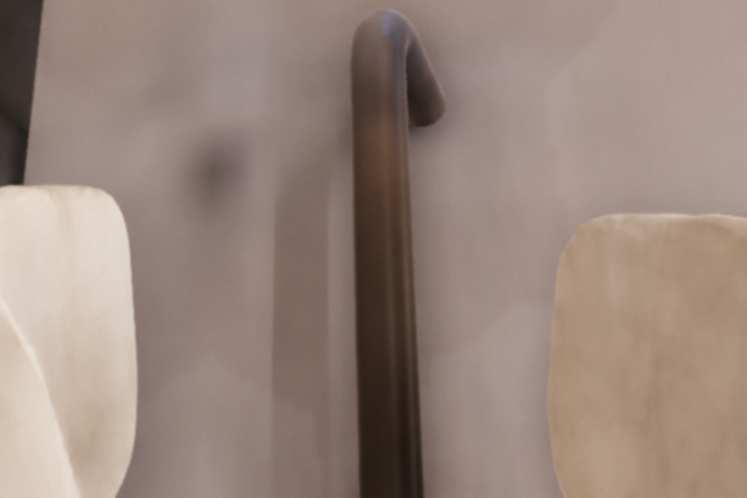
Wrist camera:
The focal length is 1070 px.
### In the wrist-mounted camera's picture, how far above or below the tool's aim does point 255,418 appear, in millimeters? Reply in plain English.
Looks like 30 millimetres down.

### In the wrist-mounted camera's picture, how far above or below the tool's aim does point 505,378 appear, in millimeters? Reply in plain English.
Looks like 21 millimetres down.

### is point 505,378 more right than the gripper fingers
yes

### Is the gripper going to be short of point 255,418 even after moving 100 millimetres in the direction it points?
no

### How far does the arm still need to advance before the fingertips are even with point 505,378, in millimeters? Reply in plain English.
Roughly 32 millimetres ahead of the tips.

